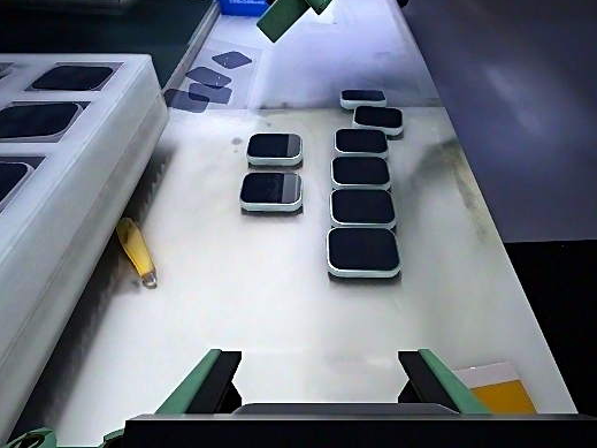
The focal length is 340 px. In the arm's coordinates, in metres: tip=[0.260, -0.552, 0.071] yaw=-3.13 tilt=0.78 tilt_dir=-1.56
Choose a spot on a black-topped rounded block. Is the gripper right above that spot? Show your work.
Black-topped rounded block: pixel (364, 200)
Where the gripper would land: (317, 402)
Gap right in the image ≈ 0.036 m
Gap up in the image ≈ 0.132 m
Image right, in the arm's axes = (cos(yaw), sin(yaw)) = (cos(-3.13), sin(-3.13)) = (-1.000, -0.012)
Image up, in the arm's axes = (-sin(yaw), cos(yaw)) = (0.012, -1.000)
Move = gap right × image right + gap up × image up = 0.036 × (-1.000, -0.012) + 0.132 × (0.012, -1.000) = (-0.034, -0.132) m
New position = tip + move = (0.260, -0.552) + (-0.034, -0.132) = (0.226, -0.684) m
Length of the move = √((-0.034)² + (-0.132)²) = 0.136 m
Lined up (within 0.02 m)? 0.136 ≥ 0.02, so no
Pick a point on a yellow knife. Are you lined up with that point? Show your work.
Yellow knife: pixel (140, 251)
Where the gripper would land: (317, 402)
Gap right in the image ≈ -0.118 m
Gap up in the image ≈ 0.090 m
Image right, in the arm's axes = (cos(yaw), sin(yaw)) = (cos(-3.13), sin(-3.13)) = (-1.000, -0.012)
Image up, in the arm's axes = (-sin(yaw), cos(yaw)) = (0.012, -1.000)
Move = gap right × image right + gap up × image up = -0.118 × (-1.000, -0.012) + 0.090 × (0.012, -1.000) = (0.119, -0.089) m
New position = tip + move = (0.260, -0.552) + (0.119, -0.089) = (0.379, -0.641) m
Length of the move = √(0.119² + (-0.089)²) = 0.149 m
Lined up (within 0.02 m)? 0.149 ≥ 0.02, so no
